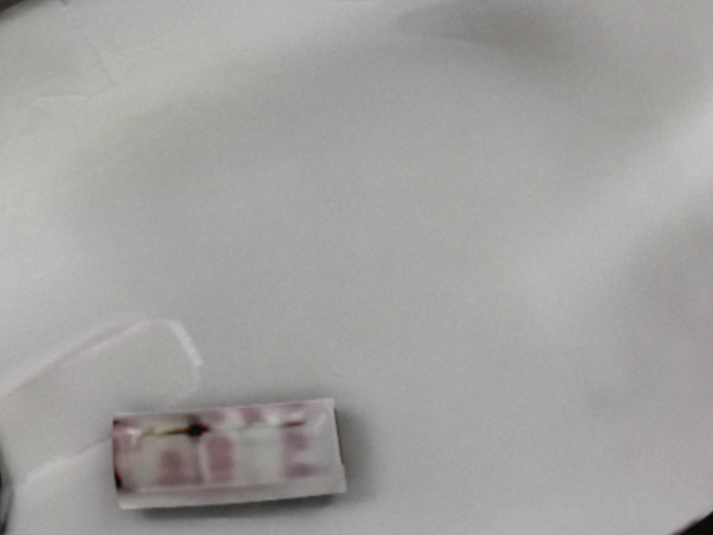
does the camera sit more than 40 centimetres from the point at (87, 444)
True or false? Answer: false
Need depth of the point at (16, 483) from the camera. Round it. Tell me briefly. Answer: Maybe 17 centimetres.
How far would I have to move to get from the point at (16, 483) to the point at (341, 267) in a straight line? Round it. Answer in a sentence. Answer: That's roughly 14 centimetres.
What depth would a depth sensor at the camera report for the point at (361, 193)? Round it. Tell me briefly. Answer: Around 23 centimetres.
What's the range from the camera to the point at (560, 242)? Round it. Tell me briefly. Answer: 23 centimetres, roughly.
